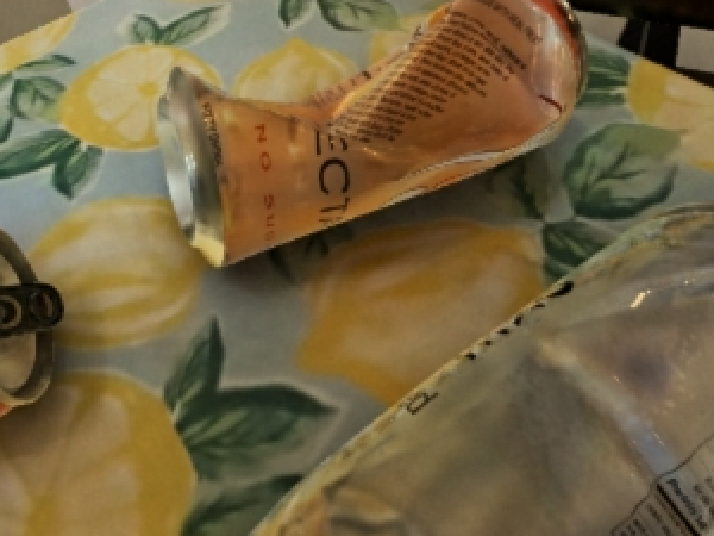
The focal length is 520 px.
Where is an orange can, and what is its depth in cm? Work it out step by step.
Position in the image: (505, 55)
Edge pixels: (167, 175), (590, 59)
Size in the image = √((590 - 167)² + (175 - 59)²) = 439 px
Physical size ≈ 15.2 cm
Depth = focal length · physical size / size in the image = 520 · 15.2 / 439 = 18.0 cm
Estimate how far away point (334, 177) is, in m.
0.147
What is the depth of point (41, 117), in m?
0.246
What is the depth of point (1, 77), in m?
0.268
